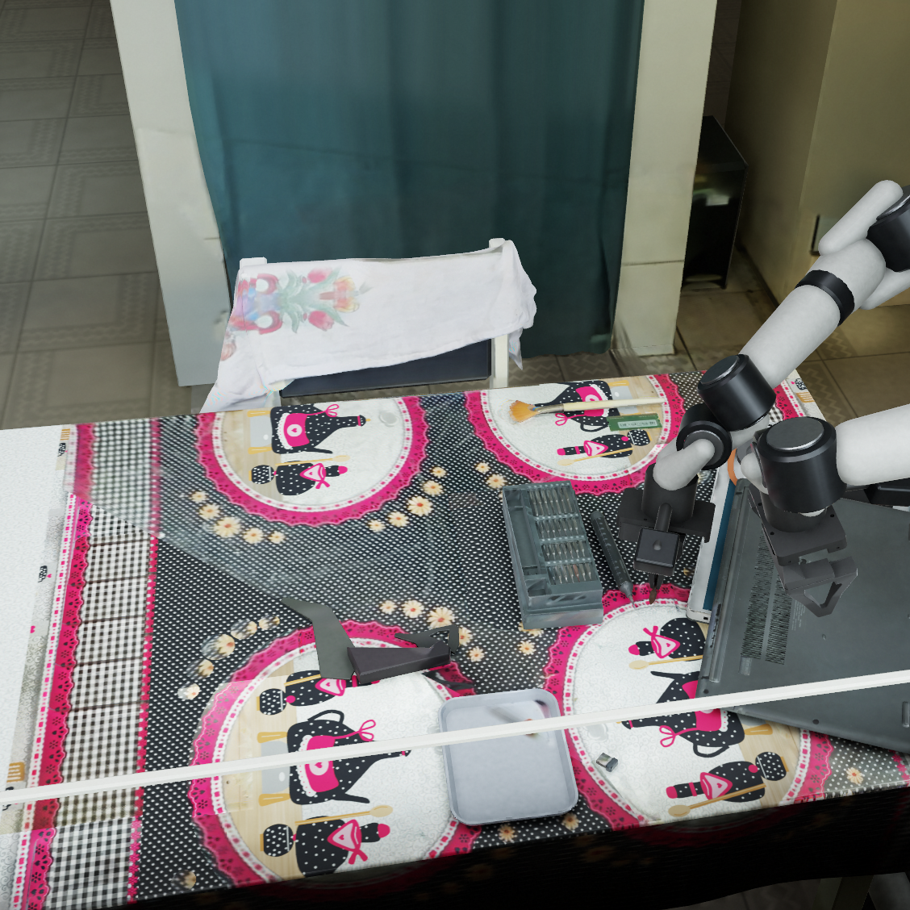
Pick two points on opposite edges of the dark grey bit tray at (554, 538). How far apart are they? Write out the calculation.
Real size: about 8.5 cm
Edges: (514, 553), (587, 536)
Apparent size = sqrt((587 - 514)^2 + (553 - 536)^2) = 75 px
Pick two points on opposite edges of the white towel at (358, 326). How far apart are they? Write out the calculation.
Real size: about 44.3 cm
Edges: (224, 339), (536, 309)
Apparent size = sqrt((536 - 224)^2 + (339 - 309)^2) = 313 px
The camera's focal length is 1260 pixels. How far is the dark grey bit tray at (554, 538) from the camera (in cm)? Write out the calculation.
Distance from the camera = focal length * real size / apparent size = 1260 * 8.5 / 75 = 142.8 cm
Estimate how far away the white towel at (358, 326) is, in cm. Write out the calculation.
Distance from the camera = focal length * real size / apparent size = 1260 * 44.3 / 313 = 178.3 cm
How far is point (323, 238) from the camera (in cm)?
272.0
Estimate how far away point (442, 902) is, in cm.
122.3
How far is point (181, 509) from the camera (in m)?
1.518
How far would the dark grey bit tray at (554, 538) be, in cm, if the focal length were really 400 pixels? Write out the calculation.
Distance from the camera = focal length * real size / apparent size = 400 * 8.5 / 75 = 45.3 cm
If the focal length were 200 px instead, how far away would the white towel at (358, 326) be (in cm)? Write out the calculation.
Distance from the camera = focal length * real size / apparent size = 200 * 44.3 / 313 = 28.3 cm
